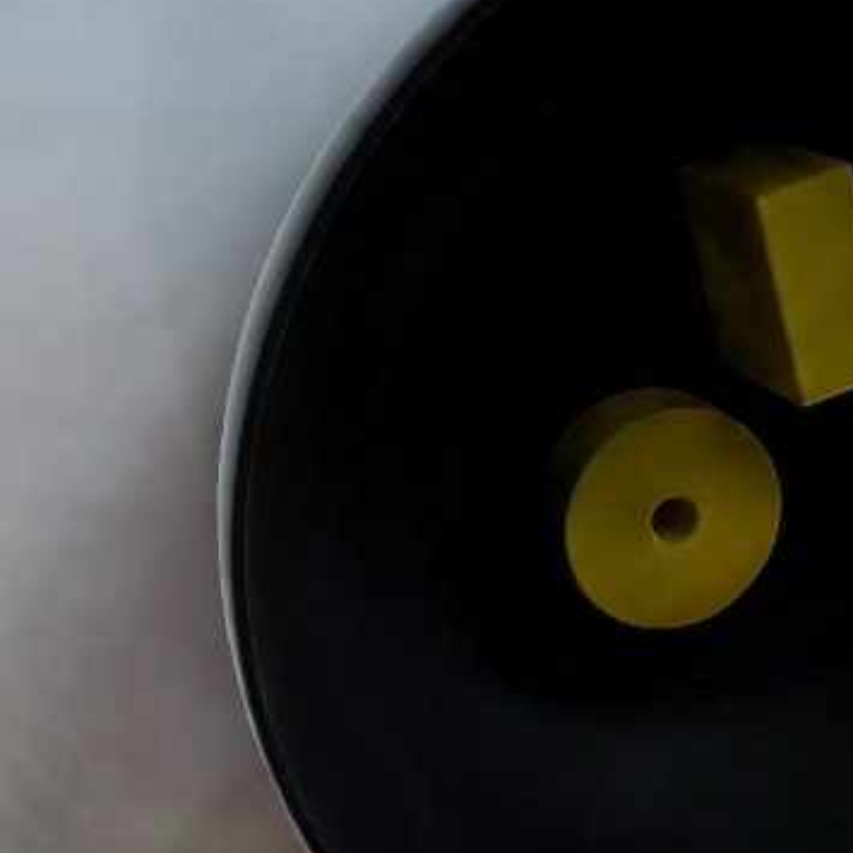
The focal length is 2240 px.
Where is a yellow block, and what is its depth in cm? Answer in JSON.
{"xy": [794, 320], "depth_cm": 31.6}
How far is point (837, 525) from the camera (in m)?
0.362
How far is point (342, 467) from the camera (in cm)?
33.2
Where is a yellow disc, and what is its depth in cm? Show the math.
Location: (714, 553)
Edge pixels: (574, 421), (743, 590)
Size in the image = √((743 − 574)² + (590 − 421)²) = 239 px
Real size ≈ 3.7 cm
Distance from the camera = focal length × real size ÷ size in the image = 2240 × 3.7 ÷ 239 = 34.7 cm
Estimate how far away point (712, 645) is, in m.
0.364
